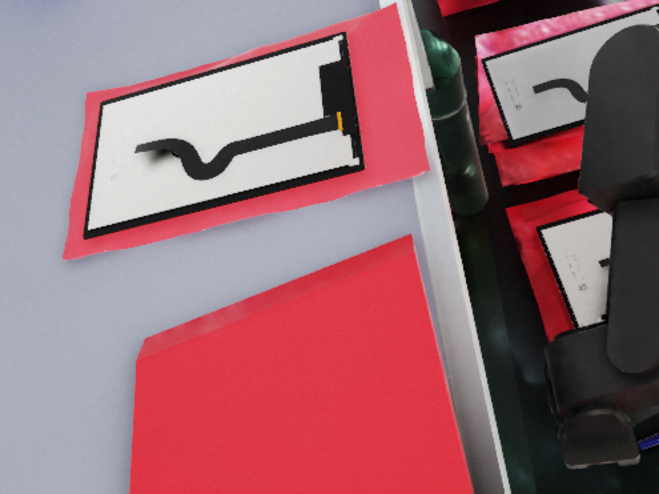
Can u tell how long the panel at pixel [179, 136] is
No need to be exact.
Measured along its longest side, the panel at pixel [179, 136] is about 0.23m.
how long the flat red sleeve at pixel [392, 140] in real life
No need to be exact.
The estimated length of the flat red sleeve at pixel [392, 140] is 0.29m.
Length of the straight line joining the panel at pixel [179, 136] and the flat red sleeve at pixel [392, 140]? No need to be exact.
From the panel at pixel [179, 136] to the flat red sleeve at pixel [392, 140] it is 0.18m.
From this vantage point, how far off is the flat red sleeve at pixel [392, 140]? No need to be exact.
The distance between the camera and the flat red sleeve at pixel [392, 140] comes out to 0.57m.
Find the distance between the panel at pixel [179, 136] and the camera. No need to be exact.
From the lens, the panel at pixel [179, 136] is about 0.63m away.
